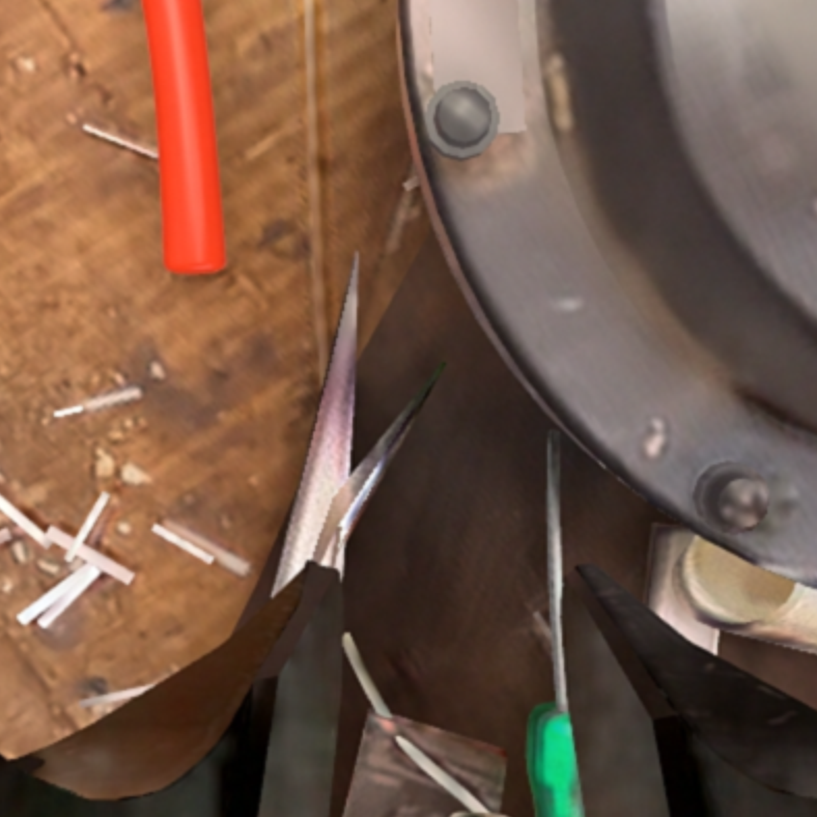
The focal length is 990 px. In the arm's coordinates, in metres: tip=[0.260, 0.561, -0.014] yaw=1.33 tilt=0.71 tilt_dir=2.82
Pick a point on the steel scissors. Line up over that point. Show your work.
Steel scissors: pixel (312, 536)
Going straight down, the gripper lands at: (422, 491)
Error right in the image ≈ -0.021 m
Error up in the image ≈ -0.007 m
Image right, in the arm's axes = (cos(yaw), sin(yaw)) = (cos(1.33), sin(1.33)) = (0.238, 0.971)
Image up, in the arm's axes = (-sin(yaw), cos(yaw)) = (-0.971, 0.238)
Move = error right · image right + error up · image up = -0.021 · (0.238, 0.971) + (-0.007) · (-0.971, 0.238) = (0.002, -0.022) m
Target = tip + move = (0.260, 0.561) + (0.002, -0.022) = (0.262, 0.539) m
Distance to move = √(0.002² + (-0.022)²) = 0.022 m
Lined up to begin with (within 0.02 m)? 0.022 ≥ 0.02, so no
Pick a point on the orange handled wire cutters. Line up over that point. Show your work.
Orange handled wire cutters: pixel (183, 164)
Going straight down, the gripper lands at: (422, 491)
Error right in the image ≈ -0.043 m
Error up in the image ≈ 0.063 m
Image right, in the arm's axes = (cos(yaw), sin(yaw)) = (cos(1.33), sin(1.33)) = (0.238, 0.971)
Image up, in the arm's axes = (-sin(yaw), cos(yaw)) = (-0.971, 0.238)
Move = error right · image right + error up · image up = -0.043 · (0.238, 0.971) + 0.063 · (-0.971, 0.238) = (-0.071, -0.027) m
Target = tip + move = (0.260, 0.561) + (-0.071, -0.027) = (0.189, 0.534) m
Distance to move = √((-0.071)² + (-0.027)²) = 0.076 m
Lined up to begin with (within 0.02 m)? 0.076 ≥ 0.02, so no
